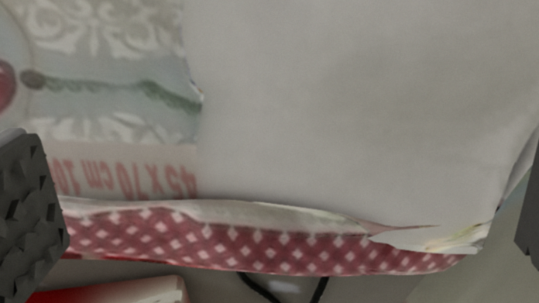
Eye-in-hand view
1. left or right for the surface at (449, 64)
Right
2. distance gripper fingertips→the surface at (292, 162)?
About 13.2 cm
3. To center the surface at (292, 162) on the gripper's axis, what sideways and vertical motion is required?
0.3 cm to the right; 5.3 cm down
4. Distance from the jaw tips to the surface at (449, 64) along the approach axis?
About 12.1 cm
